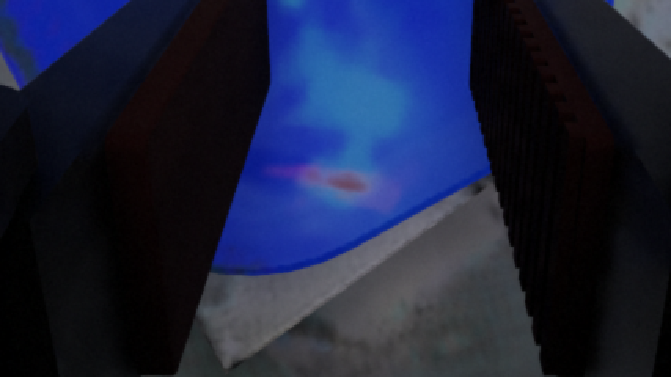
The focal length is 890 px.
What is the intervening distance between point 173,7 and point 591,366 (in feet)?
0.17

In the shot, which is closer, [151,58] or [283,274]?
[151,58]

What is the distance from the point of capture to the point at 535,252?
7.6 centimetres

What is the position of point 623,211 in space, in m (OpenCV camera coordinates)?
(0.019, 0.002, 0.059)

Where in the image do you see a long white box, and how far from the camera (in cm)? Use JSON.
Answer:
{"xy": [227, 316], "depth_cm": 14.4}

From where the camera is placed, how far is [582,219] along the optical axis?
6.4 centimetres

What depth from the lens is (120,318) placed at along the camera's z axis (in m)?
0.07

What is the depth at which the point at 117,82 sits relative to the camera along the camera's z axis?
0.230 feet

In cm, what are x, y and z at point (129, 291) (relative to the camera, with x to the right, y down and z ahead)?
(-1.6, 0.8, 6.8)

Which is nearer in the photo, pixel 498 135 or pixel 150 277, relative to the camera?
pixel 150 277

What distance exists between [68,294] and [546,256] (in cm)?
3.7

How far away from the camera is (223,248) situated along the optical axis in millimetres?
141

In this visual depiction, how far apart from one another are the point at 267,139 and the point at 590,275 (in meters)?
0.08

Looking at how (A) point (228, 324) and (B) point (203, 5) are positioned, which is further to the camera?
(A) point (228, 324)

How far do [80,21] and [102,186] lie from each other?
0.09 meters

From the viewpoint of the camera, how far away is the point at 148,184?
0.210ft

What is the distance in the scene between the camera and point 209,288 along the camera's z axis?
144mm

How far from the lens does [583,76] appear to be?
0.233ft
